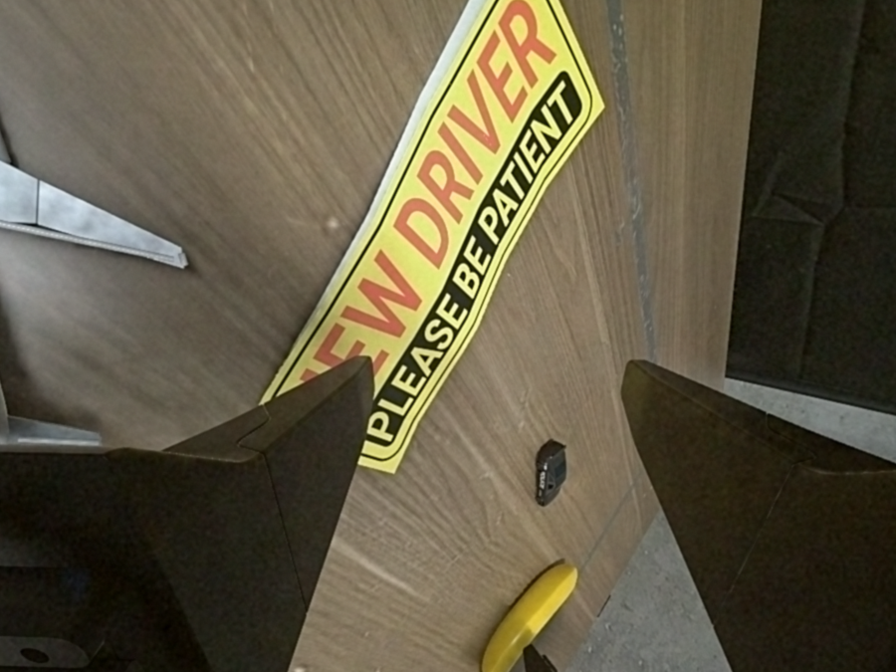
Lateral offset, tool tip to the black toy car at [548, 463]?
1: 6.8 centimetres to the left
2: 6.8 centimetres to the right
2
For the yellow toy banana at [507, 652], what's the left/right correction for the gripper?
1: 3.8 centimetres to the right
2: 3.8 centimetres to the left
1
Give me the depth of the yellow toy banana at [507, 652].
1: 44.3 centimetres
2: 22.8 centimetres
1
Estimate how far the surface at [283, 61] sits to the left or right of the gripper tips.
1: 7.7 centimetres to the left
2: 7.7 centimetres to the right
1
The surface at [122, 22]: lateral and vertical shift needed to align the TCP?
1: 11.1 centimetres to the right, 8.3 centimetres down
2: 11.1 centimetres to the left, 8.3 centimetres down
3: 11.1 centimetres to the left, 8.3 centimetres up
4: 11.1 centimetres to the right, 8.3 centimetres up
3
i need the depth for the black toy car at [548, 463]
1: 72.0 centimetres
2: 131.6 centimetres
3: 39.4 centimetres
4: 240.4 centimetres
3
At what distance from the camera does the surface at [283, 61] appear?
1: 16.1 centimetres
2: 50.1 centimetres
3: 28.4 centimetres
1
